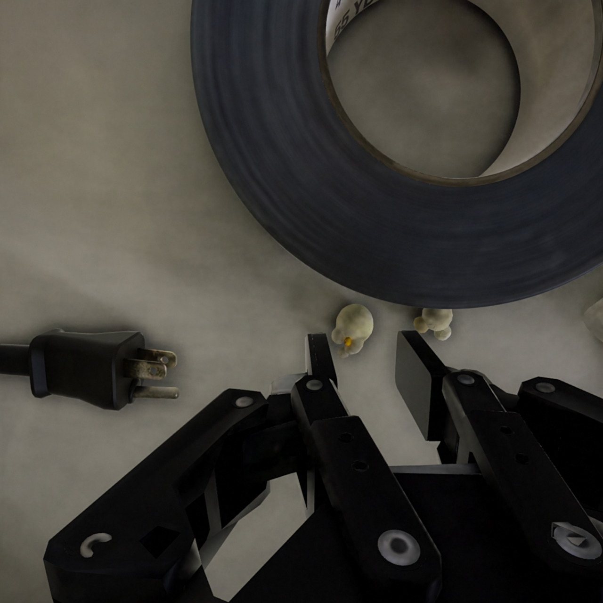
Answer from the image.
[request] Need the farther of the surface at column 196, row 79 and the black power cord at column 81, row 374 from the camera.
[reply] The black power cord at column 81, row 374.
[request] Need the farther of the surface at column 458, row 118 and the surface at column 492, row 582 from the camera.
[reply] The surface at column 458, row 118.
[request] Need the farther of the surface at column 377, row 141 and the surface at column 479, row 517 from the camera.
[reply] The surface at column 377, row 141.
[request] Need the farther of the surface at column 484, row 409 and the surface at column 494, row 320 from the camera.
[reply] The surface at column 494, row 320.
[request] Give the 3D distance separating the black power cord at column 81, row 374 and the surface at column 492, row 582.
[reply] 15.1 centimetres.
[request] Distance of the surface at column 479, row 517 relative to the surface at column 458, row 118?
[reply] 15.4 centimetres.
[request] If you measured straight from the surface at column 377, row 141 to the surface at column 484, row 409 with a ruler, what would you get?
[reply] 11.7 centimetres.
